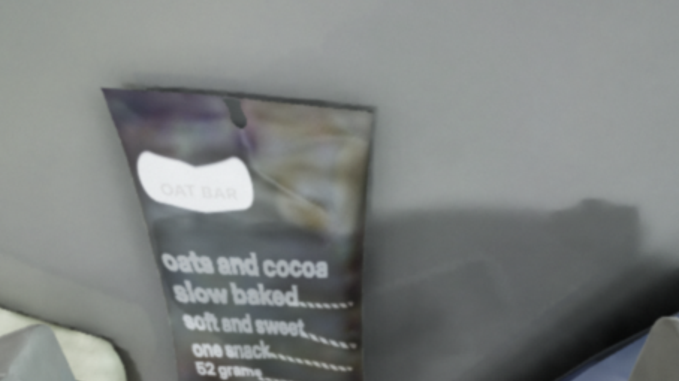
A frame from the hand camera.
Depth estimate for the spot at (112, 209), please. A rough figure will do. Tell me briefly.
Close to 15 centimetres.
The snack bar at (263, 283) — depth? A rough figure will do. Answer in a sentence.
That's 14 centimetres.
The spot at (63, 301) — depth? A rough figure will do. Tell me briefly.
Around 16 centimetres.
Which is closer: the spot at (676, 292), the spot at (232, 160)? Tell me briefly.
The spot at (232, 160), by the look of it.
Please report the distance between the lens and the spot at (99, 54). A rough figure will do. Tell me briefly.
About 13 centimetres from the camera.
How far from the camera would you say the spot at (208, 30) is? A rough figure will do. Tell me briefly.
Somewhere near 12 centimetres.
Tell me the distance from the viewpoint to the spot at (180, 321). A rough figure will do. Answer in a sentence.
I'd estimate 15 centimetres.
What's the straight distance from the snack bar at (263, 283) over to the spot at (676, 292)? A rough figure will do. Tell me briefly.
About 12 centimetres, straight-line.
